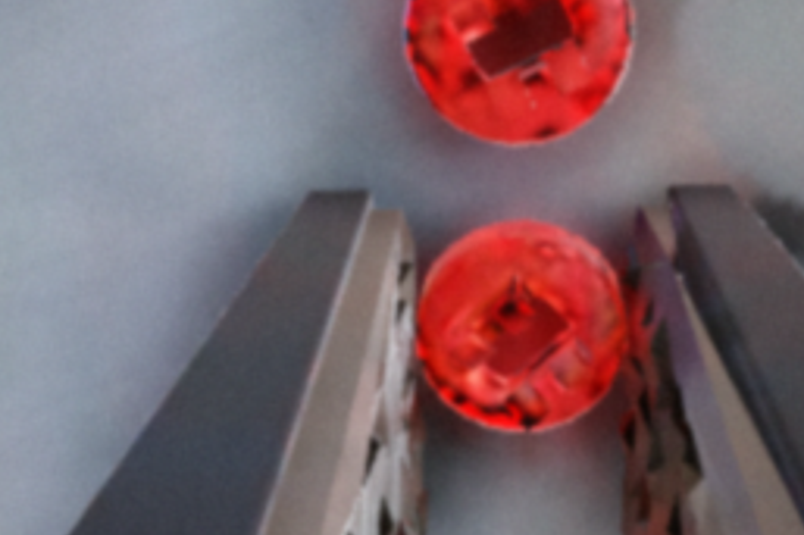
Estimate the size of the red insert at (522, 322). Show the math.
Actual span ≈ 1.3 cm
Edges: (522, 219), (522, 431)
Span in the image = 431 - 219 = 212 px
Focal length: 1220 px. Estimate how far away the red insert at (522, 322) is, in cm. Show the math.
Depth = focal length · actual span / span in the image = 1220 · 1.3 / 212 = 7.5 cm
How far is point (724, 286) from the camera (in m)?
0.060
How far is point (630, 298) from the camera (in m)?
0.077
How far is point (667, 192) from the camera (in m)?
0.076
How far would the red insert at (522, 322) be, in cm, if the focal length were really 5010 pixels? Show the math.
Depth = focal length · actual span / span in the image = 5010 · 1.3 / 212 = 30.7 cm
